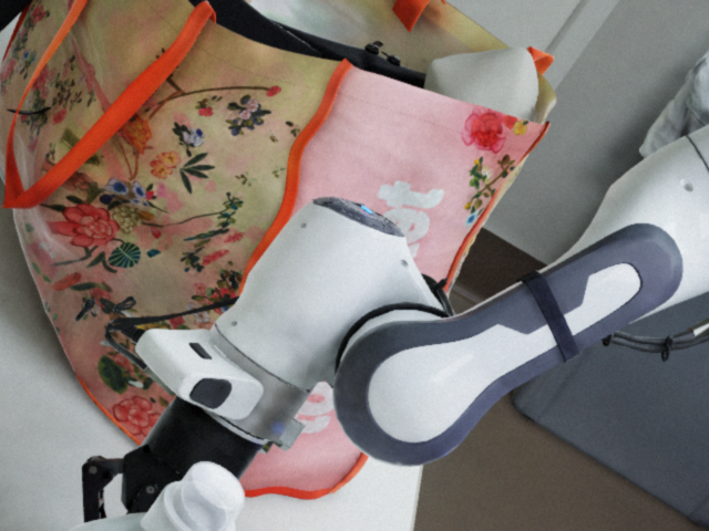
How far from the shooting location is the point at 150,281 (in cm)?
212.9

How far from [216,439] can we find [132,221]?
394 millimetres

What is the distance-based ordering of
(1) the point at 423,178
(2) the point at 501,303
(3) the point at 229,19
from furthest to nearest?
(3) the point at 229,19 → (1) the point at 423,178 → (2) the point at 501,303

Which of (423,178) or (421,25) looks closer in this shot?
(423,178)

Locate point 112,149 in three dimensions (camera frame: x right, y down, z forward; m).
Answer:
(-0.210, -0.101, 2.167)

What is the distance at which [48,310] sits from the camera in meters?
2.228

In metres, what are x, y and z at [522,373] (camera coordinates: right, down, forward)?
(0.116, 0.075, 1.722)

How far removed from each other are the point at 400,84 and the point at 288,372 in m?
0.379

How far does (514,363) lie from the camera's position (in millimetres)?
1719

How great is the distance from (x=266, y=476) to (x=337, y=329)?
43.7 cm

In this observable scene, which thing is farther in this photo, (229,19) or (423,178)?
(229,19)

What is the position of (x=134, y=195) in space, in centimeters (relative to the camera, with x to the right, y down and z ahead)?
(-18.8, -6.0, 212.8)

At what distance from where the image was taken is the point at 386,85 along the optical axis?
2.076 m

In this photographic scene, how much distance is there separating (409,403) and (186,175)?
0.479m

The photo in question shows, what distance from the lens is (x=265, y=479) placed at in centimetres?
220.2

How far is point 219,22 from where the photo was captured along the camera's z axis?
2.241 m

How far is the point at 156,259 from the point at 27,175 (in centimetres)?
19.4

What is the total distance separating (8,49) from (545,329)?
0.890 meters

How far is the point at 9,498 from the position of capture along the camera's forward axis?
201.7 cm

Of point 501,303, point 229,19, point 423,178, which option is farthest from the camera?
point 229,19

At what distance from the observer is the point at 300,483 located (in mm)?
2236

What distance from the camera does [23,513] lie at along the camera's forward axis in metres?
2.012

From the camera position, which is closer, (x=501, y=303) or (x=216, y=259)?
(x=501, y=303)
